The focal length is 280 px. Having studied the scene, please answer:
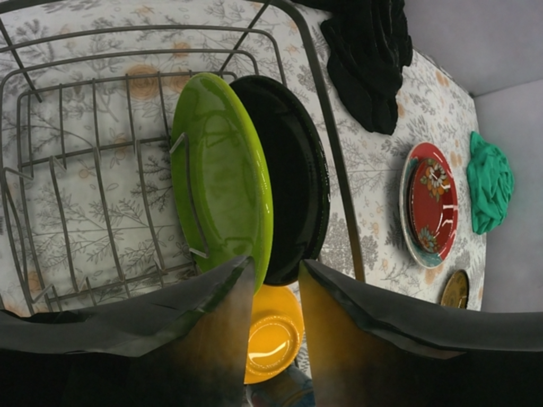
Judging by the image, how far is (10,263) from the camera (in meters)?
0.165

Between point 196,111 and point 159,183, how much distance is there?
8.3 centimetres

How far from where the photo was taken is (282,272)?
19.0 centimetres

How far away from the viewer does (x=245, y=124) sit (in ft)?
0.389

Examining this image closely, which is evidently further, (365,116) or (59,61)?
(365,116)

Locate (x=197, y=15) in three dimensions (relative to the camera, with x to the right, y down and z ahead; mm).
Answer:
(-84, -213, 263)

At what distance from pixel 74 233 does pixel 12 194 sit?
0.071m

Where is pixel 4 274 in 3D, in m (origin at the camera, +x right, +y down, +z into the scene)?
(-0.232, 0.061, 0.160)

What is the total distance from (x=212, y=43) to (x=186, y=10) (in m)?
0.055

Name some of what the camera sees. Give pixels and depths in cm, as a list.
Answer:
- dish rack (313, 63): 19.0 cm
- green cloth (488, 193): 54.0 cm
- mustard brown plate (456, 296): 51.3 cm
- black cloth (378, 35): 33.5 cm
- dark red floral plate (428, 174): 43.3 cm

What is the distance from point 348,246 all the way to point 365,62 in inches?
10.21

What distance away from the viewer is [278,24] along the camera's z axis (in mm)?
317

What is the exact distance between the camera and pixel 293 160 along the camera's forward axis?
0.570 feet

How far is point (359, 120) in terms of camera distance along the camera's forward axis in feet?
1.197

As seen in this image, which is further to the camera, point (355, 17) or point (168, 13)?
point (355, 17)

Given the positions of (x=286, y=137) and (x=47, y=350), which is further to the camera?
(x=286, y=137)

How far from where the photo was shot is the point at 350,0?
0.330 metres

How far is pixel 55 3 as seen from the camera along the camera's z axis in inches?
7.11
